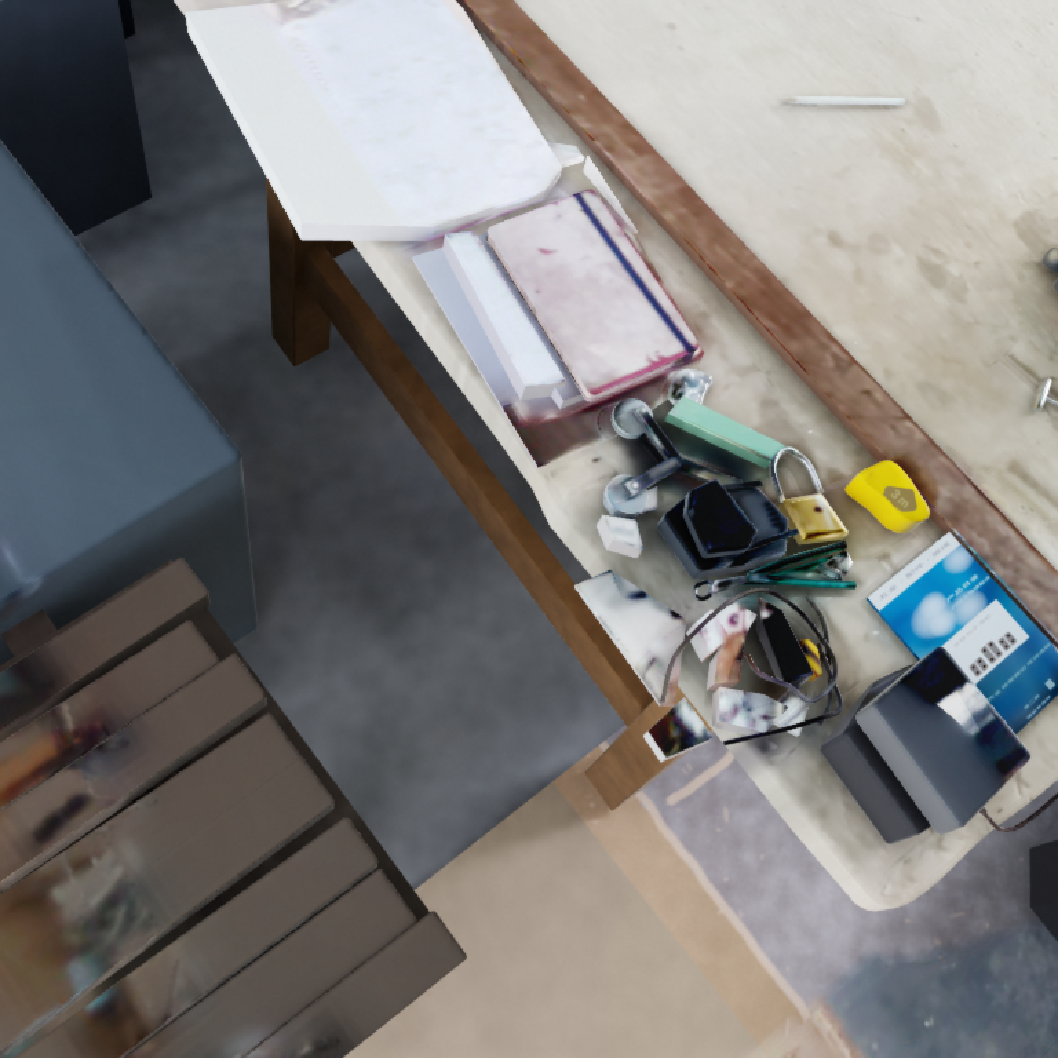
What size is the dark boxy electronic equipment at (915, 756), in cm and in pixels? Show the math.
Actual span: about 13.9 cm
Opposite edges: (858, 803), (986, 699)
Apparent span = sqrt((986 - 858)^2 + (803 - 699)^2) = 165 px
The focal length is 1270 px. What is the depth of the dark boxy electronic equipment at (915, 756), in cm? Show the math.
Depth = focal length * actual span / apparent span = 1270 * 13.9 / 165 = 107.0 cm
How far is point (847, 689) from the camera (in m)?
1.14
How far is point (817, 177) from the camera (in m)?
1.36
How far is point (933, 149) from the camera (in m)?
1.40
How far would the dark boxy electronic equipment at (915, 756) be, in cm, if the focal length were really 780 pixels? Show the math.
Depth = focal length * actual span / apparent span = 780 * 13.9 / 165 = 65.7 cm
